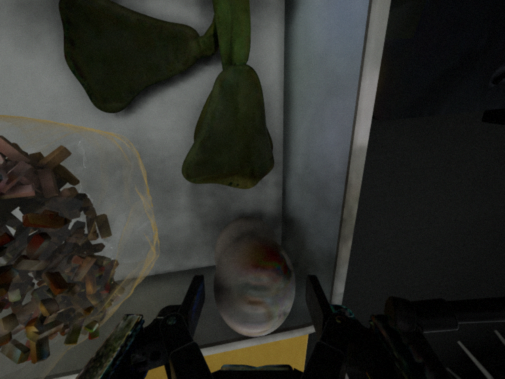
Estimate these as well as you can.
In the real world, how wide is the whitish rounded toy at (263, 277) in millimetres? 57
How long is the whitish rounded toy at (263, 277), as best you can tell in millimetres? 87
